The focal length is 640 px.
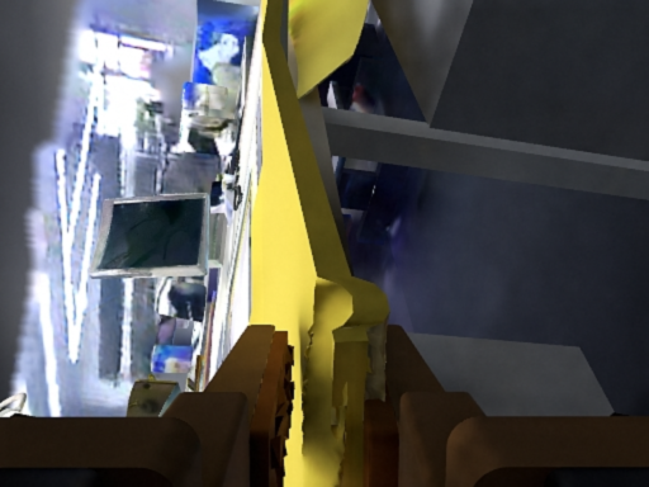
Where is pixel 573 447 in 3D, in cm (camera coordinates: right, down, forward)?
(1.4, 1.1, 3.5)

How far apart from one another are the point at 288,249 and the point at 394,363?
0.033 metres

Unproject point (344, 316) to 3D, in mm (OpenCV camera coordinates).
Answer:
(2, 8, 74)

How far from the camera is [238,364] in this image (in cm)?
8.2

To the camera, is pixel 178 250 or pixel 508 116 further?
pixel 178 250

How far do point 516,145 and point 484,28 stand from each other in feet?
2.088

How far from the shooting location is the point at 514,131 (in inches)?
24.41

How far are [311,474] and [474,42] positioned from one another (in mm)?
539

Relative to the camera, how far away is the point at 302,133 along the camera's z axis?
0.106 m

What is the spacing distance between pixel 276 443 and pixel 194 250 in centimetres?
106.3

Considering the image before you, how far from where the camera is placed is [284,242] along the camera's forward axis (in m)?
0.114

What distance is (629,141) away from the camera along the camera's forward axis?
0.639 m

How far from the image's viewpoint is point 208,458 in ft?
0.165

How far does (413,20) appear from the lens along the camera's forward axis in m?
0.694

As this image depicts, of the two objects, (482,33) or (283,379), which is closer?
(283,379)

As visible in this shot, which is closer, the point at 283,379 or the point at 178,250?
the point at 283,379

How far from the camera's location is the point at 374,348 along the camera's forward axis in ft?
0.232
